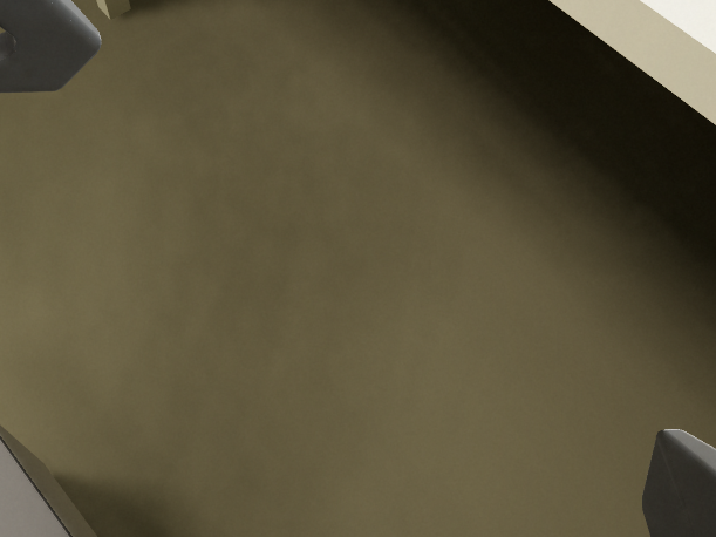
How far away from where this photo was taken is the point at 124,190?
3.693ft

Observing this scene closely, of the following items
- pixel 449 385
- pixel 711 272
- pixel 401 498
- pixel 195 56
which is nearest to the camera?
pixel 401 498

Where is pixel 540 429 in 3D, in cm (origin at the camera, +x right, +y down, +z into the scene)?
(21.5, 19.0, 100.2)

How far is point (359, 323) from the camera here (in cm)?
105.2

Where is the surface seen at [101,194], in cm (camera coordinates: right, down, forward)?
(-36.5, -10.6, 112.1)

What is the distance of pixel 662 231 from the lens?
113.7 centimetres

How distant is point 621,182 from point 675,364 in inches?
10.59

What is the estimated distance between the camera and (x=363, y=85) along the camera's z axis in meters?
1.232

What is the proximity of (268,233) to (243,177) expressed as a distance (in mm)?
101

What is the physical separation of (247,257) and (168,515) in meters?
0.341

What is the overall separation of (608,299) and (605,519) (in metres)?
0.277

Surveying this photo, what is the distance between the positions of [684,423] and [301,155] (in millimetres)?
603

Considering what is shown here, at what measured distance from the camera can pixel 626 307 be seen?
3.549 feet

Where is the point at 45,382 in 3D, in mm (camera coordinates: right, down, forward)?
(-390, 142, 993)

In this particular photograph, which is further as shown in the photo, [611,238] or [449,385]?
[611,238]

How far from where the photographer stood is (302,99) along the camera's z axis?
1215mm

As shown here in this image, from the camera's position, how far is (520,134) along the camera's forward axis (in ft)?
3.943

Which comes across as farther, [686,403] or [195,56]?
[195,56]

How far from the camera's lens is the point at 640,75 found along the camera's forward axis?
49.73 inches

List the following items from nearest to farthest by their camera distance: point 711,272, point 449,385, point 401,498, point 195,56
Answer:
point 401,498 → point 449,385 → point 711,272 → point 195,56

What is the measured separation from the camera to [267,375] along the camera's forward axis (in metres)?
1.014

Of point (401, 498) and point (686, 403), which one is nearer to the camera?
point (401, 498)

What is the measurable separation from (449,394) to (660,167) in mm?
469
